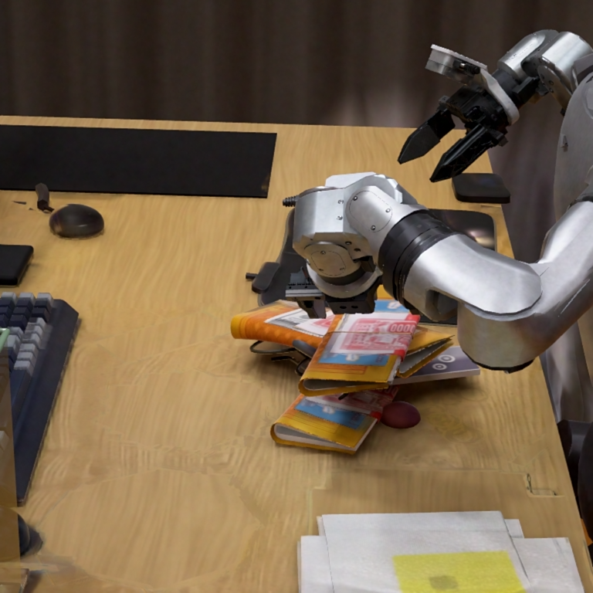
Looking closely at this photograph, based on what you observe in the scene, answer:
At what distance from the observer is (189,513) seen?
4.213 feet

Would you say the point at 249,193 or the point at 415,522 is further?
the point at 249,193

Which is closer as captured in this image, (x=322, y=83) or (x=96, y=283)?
(x=96, y=283)

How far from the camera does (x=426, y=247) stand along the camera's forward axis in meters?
1.149

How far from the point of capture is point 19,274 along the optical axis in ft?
5.654

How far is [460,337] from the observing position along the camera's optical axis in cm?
114.8

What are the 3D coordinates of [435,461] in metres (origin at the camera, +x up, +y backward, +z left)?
(-0.146, -1.374, -0.123)

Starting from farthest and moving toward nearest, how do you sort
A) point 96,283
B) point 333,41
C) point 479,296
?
point 333,41, point 96,283, point 479,296

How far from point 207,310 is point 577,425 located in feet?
1.345

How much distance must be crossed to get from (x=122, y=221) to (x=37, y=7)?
0.783 m

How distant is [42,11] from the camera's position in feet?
8.435

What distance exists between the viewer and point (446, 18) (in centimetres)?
261.0

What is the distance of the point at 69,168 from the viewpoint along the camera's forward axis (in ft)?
6.817

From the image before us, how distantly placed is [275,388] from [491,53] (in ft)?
3.931

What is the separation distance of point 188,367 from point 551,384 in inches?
51.96

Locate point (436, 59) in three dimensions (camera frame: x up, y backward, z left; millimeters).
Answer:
(249, -1628, -147)

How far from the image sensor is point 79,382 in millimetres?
1502

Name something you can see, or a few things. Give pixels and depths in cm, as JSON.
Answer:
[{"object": "mouse", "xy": [81, 215], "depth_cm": 185.4}, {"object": "black desk mat", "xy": [147, 161], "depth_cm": 211.2}, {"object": "reddish-purple ovoid", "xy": [393, 418], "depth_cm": 142.8}]
